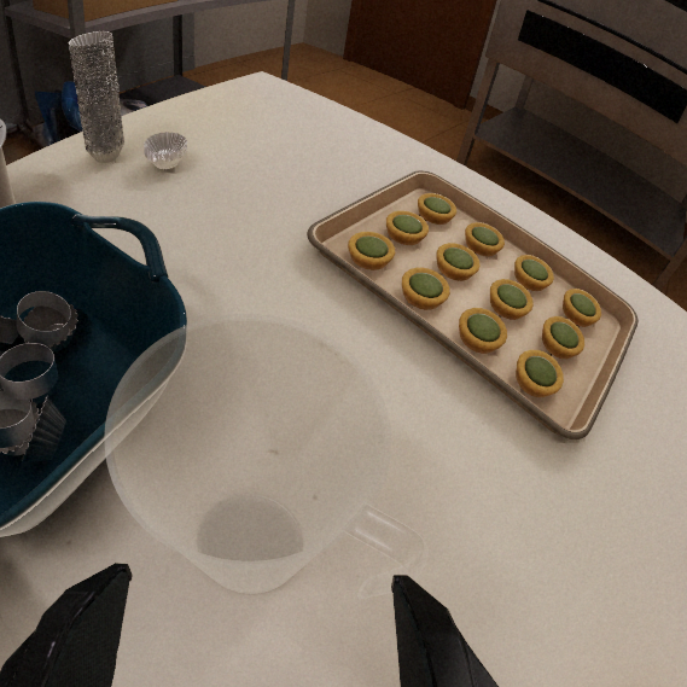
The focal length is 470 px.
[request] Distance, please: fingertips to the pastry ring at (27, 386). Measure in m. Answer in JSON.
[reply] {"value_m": 0.27}
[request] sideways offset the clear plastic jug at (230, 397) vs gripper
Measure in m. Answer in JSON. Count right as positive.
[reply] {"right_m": -0.03}
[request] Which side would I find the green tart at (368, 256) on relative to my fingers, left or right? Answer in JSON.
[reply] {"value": "right"}
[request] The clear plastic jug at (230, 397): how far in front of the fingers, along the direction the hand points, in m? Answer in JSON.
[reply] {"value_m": 0.12}
